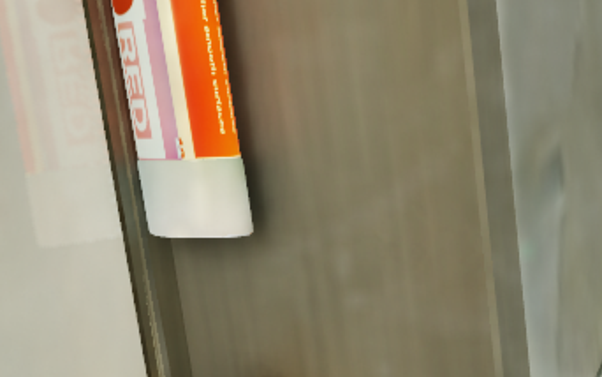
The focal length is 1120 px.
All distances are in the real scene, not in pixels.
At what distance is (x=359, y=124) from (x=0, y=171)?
7.3cm

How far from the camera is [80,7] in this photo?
0.23 metres

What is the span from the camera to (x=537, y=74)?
0.68 meters

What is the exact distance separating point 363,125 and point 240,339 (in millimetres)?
58

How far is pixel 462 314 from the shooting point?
22.9 centimetres

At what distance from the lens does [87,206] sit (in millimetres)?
226

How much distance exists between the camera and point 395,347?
236 millimetres

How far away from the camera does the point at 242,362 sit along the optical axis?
253mm

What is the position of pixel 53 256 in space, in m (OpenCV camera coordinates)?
(-0.048, 0.013, 0.214)

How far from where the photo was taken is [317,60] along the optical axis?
0.23 meters

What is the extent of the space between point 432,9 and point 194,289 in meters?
0.08

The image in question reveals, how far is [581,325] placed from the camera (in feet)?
2.54

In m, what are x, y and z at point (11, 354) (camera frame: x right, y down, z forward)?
(-0.053, 0.030, 0.199)

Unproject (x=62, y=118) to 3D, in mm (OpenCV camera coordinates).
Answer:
(-47, -14, 221)

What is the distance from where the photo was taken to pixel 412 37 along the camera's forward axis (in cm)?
22.2
